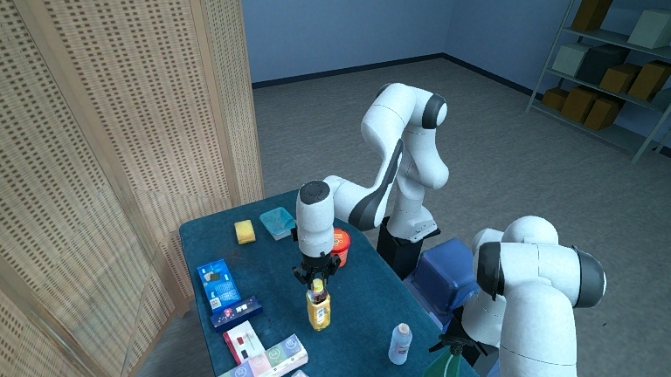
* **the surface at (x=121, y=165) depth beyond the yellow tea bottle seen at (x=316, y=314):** 31.2 centimeters
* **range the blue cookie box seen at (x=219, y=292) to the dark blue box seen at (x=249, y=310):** 12.6 centimeters
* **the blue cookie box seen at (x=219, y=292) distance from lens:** 119.6 centimeters
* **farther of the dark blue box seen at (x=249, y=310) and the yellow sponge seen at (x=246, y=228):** the yellow sponge
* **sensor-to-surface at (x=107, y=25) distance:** 109.3 centimeters
